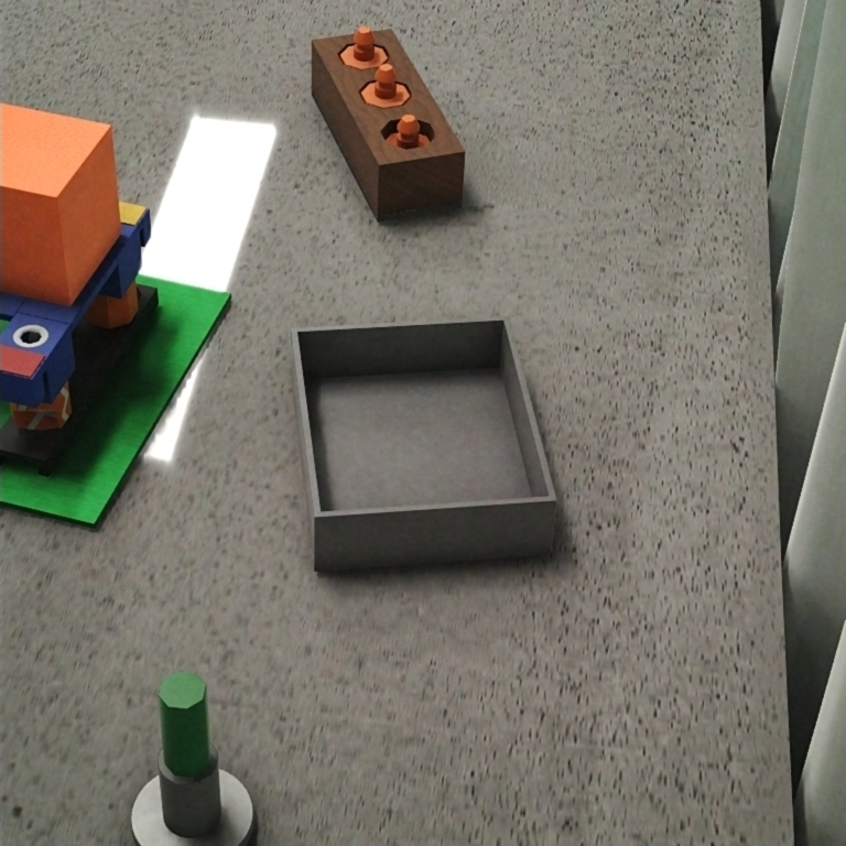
The bin at (387, 448): how wide, in centimetres?
Close to 10.7 cm.
Jaw opening for the green rod at (183, 747), in centimetres?
I'd estimate 1.7 cm.
How far is the bin at (387, 448) from me, looking through this camera, in centimetres?
About 84.4 cm.
